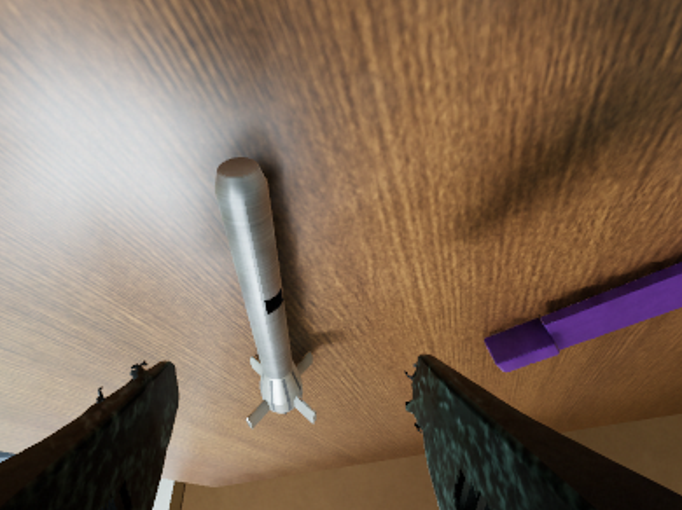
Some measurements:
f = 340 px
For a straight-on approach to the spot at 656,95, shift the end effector 8 centimeters right and 7 centimeters up.
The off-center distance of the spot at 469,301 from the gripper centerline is 7 centimeters right.
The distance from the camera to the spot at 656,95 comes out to 8 centimeters.
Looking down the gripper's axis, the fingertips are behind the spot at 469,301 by 4 centimeters.
